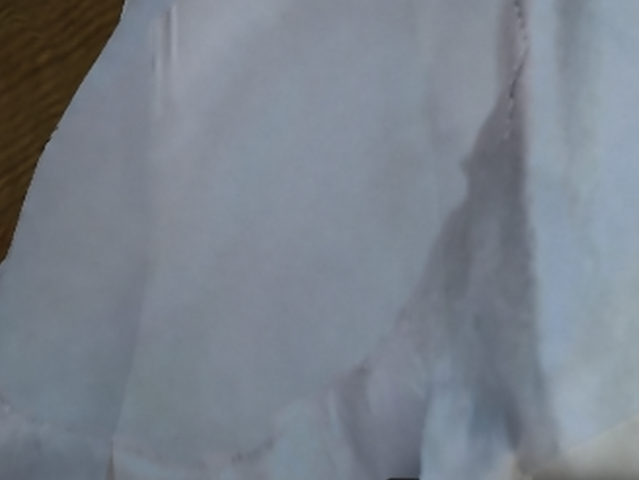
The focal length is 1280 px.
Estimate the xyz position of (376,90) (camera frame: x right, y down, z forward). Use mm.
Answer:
(6, -14, 123)

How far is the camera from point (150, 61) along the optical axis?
154 mm

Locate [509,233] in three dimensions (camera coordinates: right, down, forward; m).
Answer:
(0.016, -0.001, 0.104)

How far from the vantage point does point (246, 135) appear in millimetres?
136

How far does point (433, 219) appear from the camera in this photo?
109mm

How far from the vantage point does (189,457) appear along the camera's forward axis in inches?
4.74

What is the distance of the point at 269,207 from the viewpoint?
12.8 cm

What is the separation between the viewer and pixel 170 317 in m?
0.13

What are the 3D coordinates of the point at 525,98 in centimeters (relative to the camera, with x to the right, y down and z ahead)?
(1.7, -1.2, 10.8)

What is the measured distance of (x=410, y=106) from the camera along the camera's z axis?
0.12 meters

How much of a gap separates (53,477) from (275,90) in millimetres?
45

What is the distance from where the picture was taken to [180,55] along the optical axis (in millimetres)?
146

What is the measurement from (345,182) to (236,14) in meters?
0.03

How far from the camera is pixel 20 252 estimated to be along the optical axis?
16.6 cm
